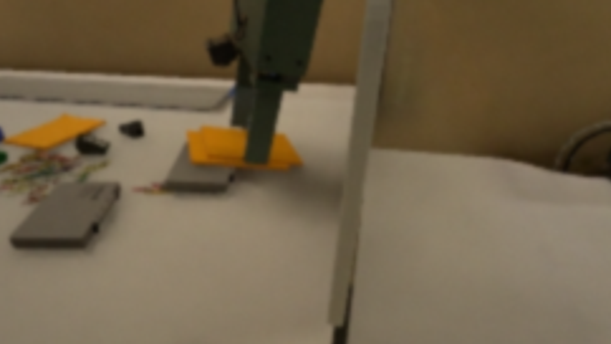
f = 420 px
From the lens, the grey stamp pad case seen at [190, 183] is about 37.9 cm away.
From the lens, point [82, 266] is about 27.9 cm away.
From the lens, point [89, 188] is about 36.1 cm away.
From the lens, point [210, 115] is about 59.6 cm away.
